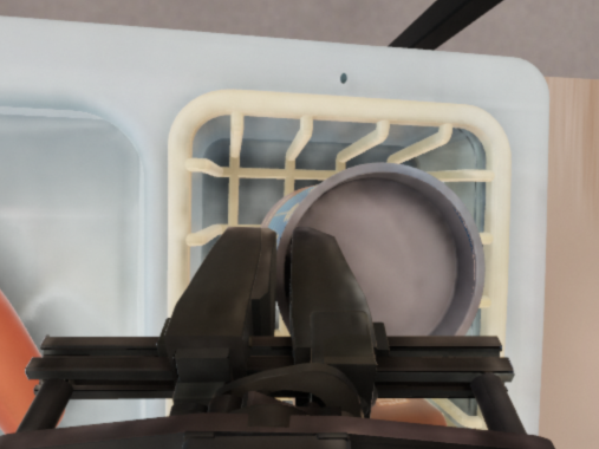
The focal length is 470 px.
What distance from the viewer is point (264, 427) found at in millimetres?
78

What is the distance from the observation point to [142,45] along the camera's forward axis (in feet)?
0.548

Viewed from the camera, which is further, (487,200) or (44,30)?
(487,200)

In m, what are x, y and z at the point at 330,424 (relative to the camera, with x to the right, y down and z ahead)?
(0.005, 0.034, 0.078)

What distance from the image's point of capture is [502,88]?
191 mm

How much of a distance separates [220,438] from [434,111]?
0.142 meters

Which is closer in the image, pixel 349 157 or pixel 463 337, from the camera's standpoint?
pixel 463 337

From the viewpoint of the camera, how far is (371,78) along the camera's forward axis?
18.2 cm

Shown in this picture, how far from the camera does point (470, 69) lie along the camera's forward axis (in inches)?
7.43

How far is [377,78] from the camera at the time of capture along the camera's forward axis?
182 millimetres

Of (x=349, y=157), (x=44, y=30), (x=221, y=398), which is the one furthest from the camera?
(x=349, y=157)

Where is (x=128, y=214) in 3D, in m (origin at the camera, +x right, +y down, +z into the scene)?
(-0.081, -0.005, 0.221)

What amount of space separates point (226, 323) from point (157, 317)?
0.089 meters

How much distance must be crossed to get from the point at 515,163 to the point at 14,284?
0.743 ft

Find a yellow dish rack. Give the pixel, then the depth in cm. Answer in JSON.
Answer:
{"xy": [434, 117], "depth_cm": 17.7}

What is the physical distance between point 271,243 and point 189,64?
0.086 metres

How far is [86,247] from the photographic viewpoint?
0.716 ft

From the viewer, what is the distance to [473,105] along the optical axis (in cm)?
18.2
